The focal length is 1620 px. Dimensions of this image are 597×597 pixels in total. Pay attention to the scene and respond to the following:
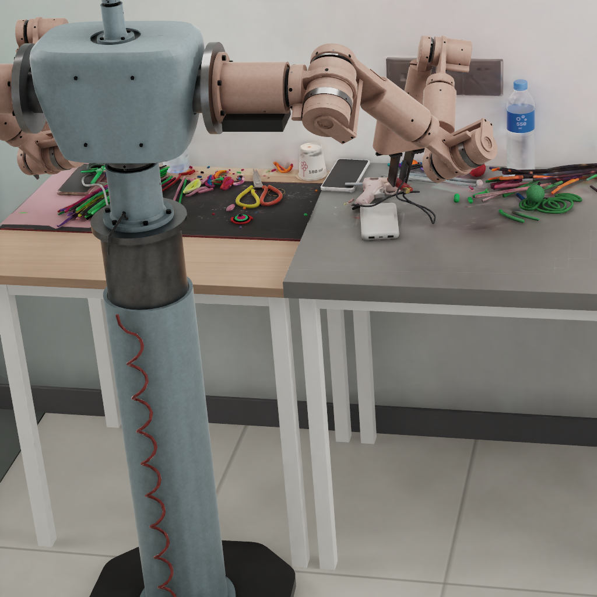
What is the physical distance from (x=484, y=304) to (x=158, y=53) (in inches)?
33.45

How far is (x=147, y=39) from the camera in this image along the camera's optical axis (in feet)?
9.528

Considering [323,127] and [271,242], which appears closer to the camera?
[323,127]

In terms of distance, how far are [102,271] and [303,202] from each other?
50.8 cm

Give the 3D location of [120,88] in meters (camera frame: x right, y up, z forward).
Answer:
(-0.315, 0.372, 2.879)

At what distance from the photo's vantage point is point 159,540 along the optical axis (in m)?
3.364

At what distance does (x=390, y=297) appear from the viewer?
128.67 inches

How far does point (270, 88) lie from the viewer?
9.470ft

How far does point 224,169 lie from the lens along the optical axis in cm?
386.2

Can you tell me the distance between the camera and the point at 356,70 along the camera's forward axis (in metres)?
2.937

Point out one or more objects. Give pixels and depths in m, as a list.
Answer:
- white paper cup [306,172]: 3.768 m
- scissors [256,177]: 3.777 m
- phone [355,171]: 3.737 m
- white power bank [383,228]: 3.445 m
- water bottle [523,112]: 3.580 m

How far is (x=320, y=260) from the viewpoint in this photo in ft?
11.068

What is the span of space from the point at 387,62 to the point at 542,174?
1.410 feet

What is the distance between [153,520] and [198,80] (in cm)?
96.1

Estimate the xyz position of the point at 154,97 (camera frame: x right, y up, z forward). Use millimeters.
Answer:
(-256, 357, 2878)

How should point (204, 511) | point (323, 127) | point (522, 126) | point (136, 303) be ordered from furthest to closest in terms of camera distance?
point (522, 126) → point (204, 511) → point (136, 303) → point (323, 127)

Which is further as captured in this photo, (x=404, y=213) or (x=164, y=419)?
(x=404, y=213)

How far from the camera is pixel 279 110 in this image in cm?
291.2
